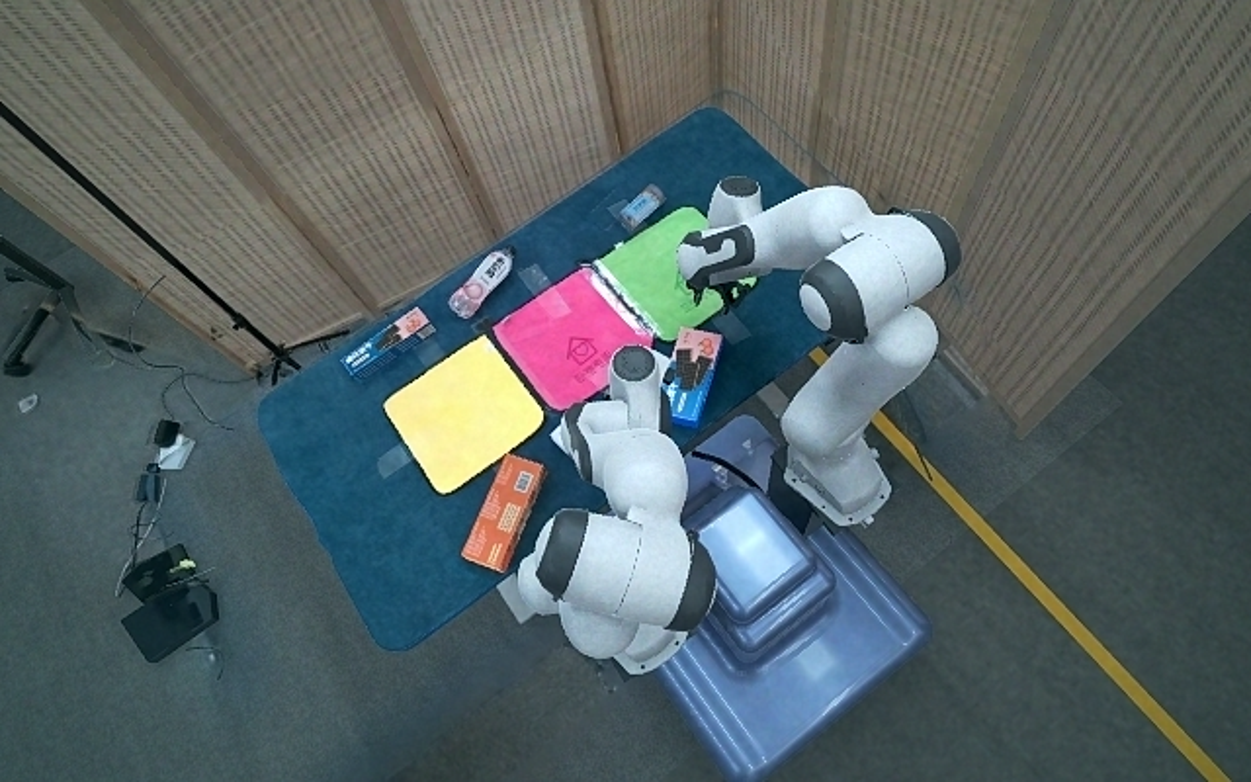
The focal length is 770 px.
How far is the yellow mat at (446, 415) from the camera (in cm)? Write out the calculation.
Actual size ≈ 28.9 cm
Opposite edges: (408, 445), (510, 367)
Size in pixels = √((510 − 408)² + (445 − 367)²) = 128 px
Depth = focal length × actual size / size in pixels = 770 × 28.9 / 128 = 173.9 cm
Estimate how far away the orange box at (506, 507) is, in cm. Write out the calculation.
Actual size ≈ 23.5 cm
Opposite edges: (482, 564), (527, 459)
Size in pixels = √((527 − 482)² + (564 − 459)²) = 114 px
Depth = focal length × actual size / size in pixels = 770 × 23.5 / 114 = 158.7 cm
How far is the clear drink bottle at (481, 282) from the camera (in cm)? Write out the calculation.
Actual size ≈ 19.9 cm
Opposite edges: (455, 312), (509, 252)
Size in pixels = √((509 − 455)² + (312 − 252)²) = 81 px
Depth = focal length × actual size / size in pixels = 770 × 19.9 / 81 = 189.2 cm
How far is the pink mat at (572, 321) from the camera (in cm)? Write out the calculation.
Actual size ≈ 30.1 cm
Opposite edges: (514, 371), (611, 289)
Size in pixels = √((611 − 514)² + (371 − 289)²) = 127 px
Depth = focal length × actual size / size in pixels = 770 × 30.1 / 127 = 182.5 cm
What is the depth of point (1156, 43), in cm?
131.0
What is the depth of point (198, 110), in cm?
182.5
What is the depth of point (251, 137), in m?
1.93
